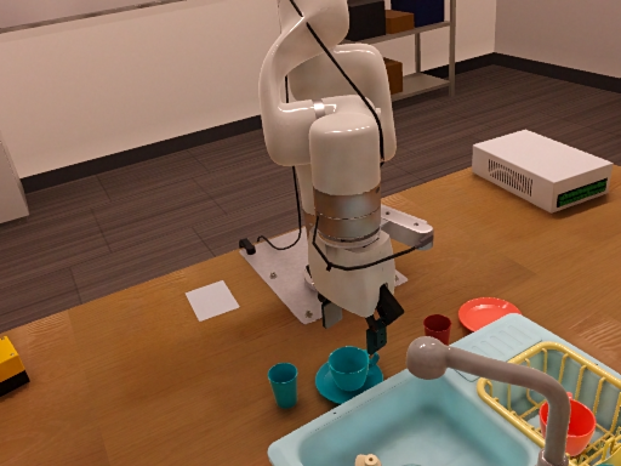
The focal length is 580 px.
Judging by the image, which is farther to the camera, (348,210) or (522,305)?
(522,305)

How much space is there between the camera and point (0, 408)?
2.921 ft

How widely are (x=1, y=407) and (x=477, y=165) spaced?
1094 millimetres

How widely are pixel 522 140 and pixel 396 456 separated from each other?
933 millimetres

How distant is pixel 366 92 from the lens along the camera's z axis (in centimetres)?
93.3

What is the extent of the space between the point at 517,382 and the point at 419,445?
260 millimetres

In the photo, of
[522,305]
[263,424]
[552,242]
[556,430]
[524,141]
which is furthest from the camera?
[524,141]

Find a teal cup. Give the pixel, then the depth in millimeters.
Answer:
(286,384), 798 millimeters

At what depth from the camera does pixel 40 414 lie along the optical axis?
87.0 centimetres

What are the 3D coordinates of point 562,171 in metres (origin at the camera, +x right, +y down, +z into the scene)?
(0.524, -0.128, 1.212)

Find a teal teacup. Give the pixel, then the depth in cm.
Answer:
(345, 364), 86.6 cm

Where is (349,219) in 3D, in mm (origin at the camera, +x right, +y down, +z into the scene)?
(44, -16, 651)

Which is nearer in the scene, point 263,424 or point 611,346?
point 263,424

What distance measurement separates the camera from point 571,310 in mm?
946

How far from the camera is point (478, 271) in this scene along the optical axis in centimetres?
106.8

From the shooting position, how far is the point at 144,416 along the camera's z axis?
0.843m

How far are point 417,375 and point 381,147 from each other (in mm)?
284

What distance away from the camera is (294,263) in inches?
45.38

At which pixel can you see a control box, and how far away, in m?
(571, 171), 1.207 m

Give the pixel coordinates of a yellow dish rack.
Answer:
(573, 354)

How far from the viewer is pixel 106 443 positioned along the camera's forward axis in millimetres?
807
